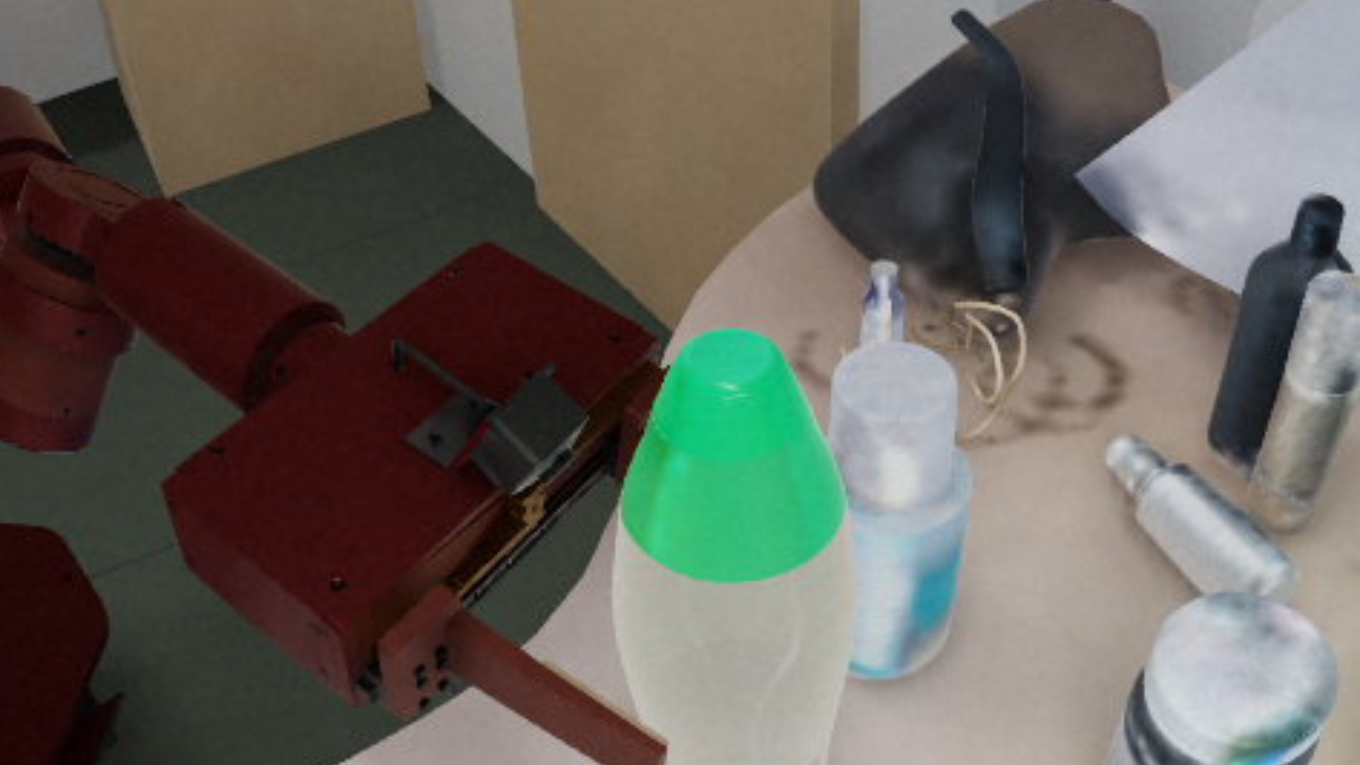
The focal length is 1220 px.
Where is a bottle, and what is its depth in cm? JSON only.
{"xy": [685, 591], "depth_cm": 26.5}
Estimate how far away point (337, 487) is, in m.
0.325
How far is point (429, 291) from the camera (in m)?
0.390
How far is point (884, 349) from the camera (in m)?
0.417
